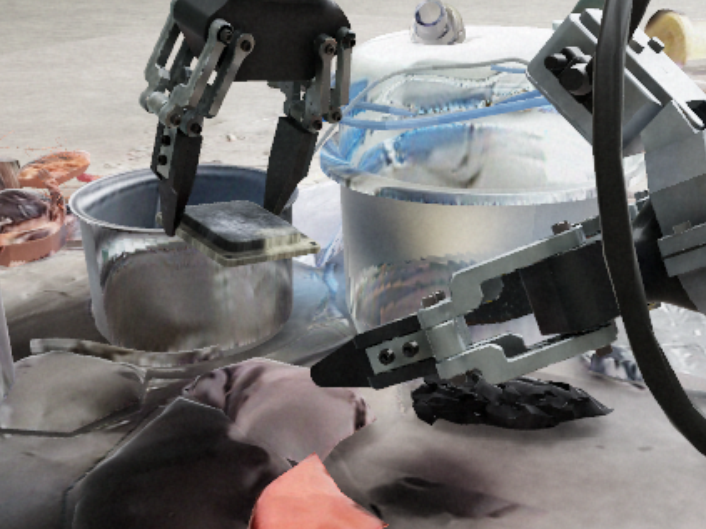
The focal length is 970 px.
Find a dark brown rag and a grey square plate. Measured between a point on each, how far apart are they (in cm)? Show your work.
Dark brown rag: at (181, 504), depth ≈ 50.3 cm
Grey square plate: at (236, 224), depth ≈ 50.3 cm
Offset in the image plane ≈ 14.8 cm
Depth offset = 50.3 - 50.3 = 0.0 cm
Total distance = sqrt(offset in the image plane^2 + depth offset^2) = sqrt(14.8^2 + 0.0^2) = 14.8 cm
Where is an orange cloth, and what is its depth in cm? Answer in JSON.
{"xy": [327, 526], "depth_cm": 52.2}
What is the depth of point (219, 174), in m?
0.82
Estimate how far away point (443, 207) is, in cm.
65.1
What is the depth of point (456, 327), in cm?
29.6
